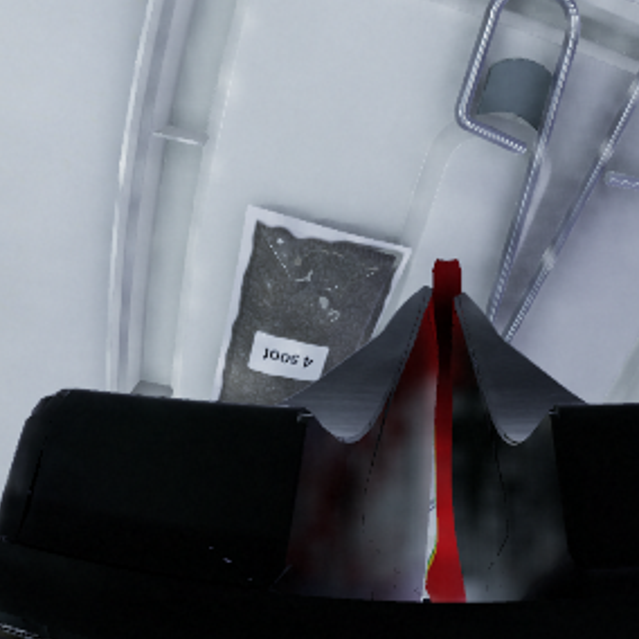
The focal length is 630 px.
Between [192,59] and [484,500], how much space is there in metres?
0.151

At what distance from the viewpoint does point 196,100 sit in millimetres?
183

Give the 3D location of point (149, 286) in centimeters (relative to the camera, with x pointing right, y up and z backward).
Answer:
(-6.0, 1.0, -21.8)

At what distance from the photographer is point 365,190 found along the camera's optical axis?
0.618 feet

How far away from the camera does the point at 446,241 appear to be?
0.191 meters

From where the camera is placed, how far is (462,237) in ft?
0.625

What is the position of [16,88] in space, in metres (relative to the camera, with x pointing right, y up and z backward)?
(-0.102, 0.069, -0.181)

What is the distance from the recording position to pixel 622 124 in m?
0.165

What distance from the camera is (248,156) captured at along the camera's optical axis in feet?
0.599

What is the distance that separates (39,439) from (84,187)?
17.7 centimetres

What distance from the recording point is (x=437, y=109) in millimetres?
174

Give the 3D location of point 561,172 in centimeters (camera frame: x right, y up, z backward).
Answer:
(7.5, 4.6, -18.4)

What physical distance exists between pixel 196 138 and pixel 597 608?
0.176 m

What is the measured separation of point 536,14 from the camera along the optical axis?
165mm

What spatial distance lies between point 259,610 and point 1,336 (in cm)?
23.6

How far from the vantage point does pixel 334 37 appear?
16.3cm
